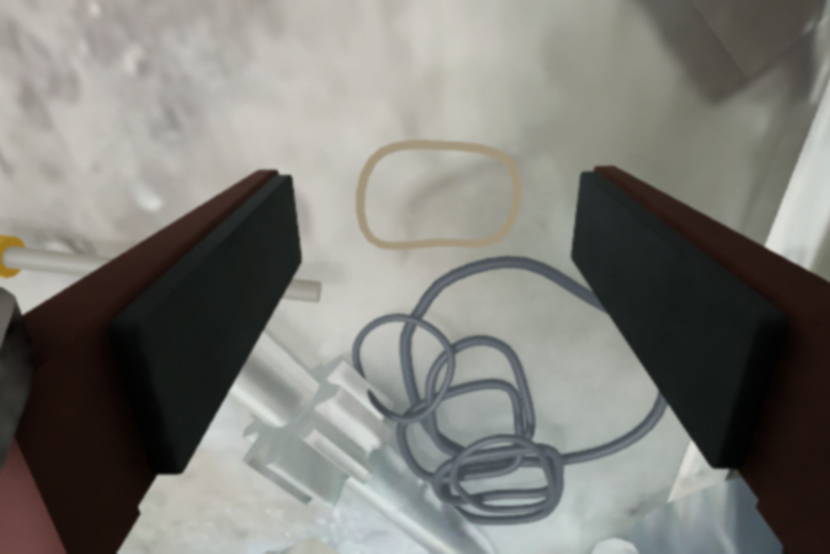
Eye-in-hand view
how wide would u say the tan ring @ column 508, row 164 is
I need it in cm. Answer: approximately 2.9 centimetres
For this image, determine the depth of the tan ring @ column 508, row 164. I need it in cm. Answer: approximately 12.8 centimetres
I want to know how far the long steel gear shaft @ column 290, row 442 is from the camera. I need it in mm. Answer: approximately 138 millimetres
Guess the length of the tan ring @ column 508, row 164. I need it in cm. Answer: approximately 4.4 centimetres
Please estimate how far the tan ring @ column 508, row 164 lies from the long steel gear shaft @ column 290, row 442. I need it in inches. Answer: approximately 3.8 inches
